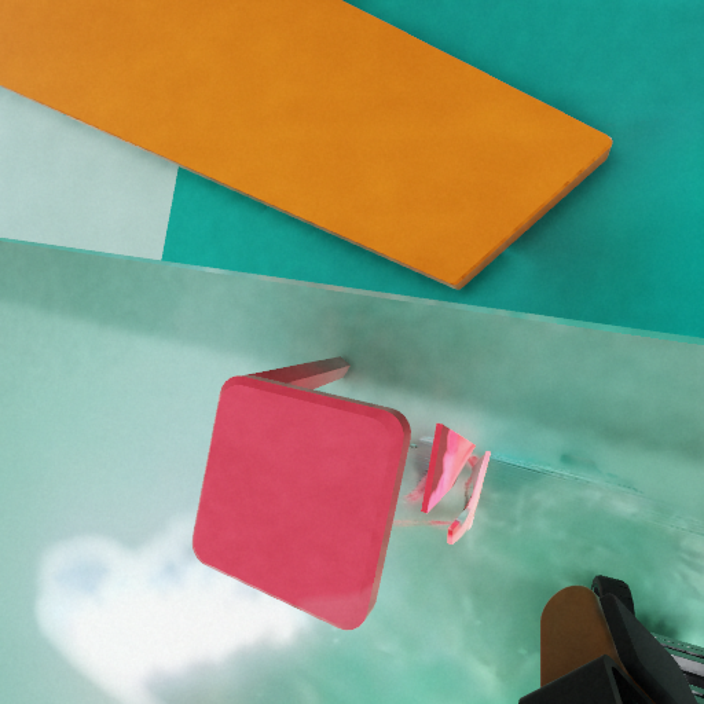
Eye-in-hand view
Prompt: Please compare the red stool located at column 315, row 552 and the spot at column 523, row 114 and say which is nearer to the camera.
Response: The spot at column 523, row 114.

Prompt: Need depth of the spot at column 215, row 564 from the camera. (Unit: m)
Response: About 0.575m.

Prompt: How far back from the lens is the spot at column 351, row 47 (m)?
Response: About 0.234m.

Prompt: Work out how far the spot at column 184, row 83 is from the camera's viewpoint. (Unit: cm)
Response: About 27.8cm.

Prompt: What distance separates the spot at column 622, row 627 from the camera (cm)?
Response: About 9.1cm.

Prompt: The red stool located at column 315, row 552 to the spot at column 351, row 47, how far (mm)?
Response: About 487mm.

